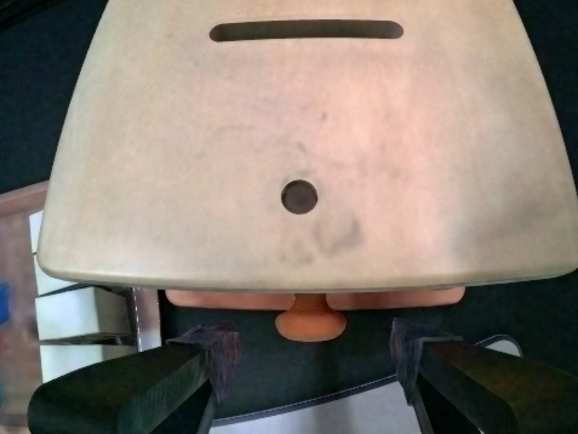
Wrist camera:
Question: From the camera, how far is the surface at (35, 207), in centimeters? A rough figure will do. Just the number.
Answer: 22

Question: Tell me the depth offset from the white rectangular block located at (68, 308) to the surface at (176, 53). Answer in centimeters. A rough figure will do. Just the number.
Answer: -5

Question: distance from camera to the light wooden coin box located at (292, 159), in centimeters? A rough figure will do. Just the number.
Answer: 9

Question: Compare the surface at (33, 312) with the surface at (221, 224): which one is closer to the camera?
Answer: surface at (221, 224)

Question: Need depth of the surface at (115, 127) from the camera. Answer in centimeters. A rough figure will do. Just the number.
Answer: 10

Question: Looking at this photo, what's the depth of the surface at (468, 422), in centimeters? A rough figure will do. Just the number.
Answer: 9

